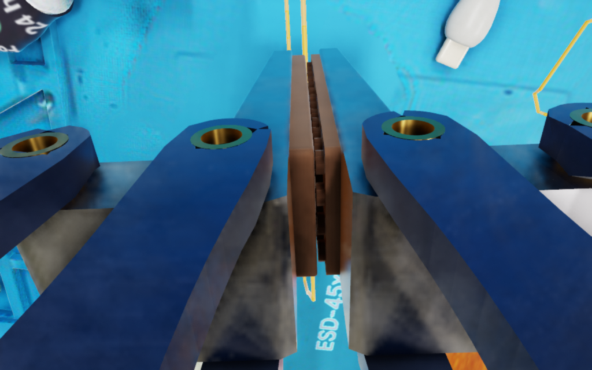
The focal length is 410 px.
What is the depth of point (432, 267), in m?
0.03
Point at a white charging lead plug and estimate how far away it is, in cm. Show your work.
Position in the image: (469, 20)
Edge pixels: (447, 20), (483, 38)
Apparent size = sqrt((483 - 447)^2 + (38 - 20)^2) = 40 px
Real size: about 1.3 cm
Depth = focal length * real size / apparent size = 410 * 1.3 / 40 = 13.3 cm
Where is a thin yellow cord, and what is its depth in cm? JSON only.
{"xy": [544, 81], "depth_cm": 14.2}
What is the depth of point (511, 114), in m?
0.15
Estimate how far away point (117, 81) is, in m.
0.15
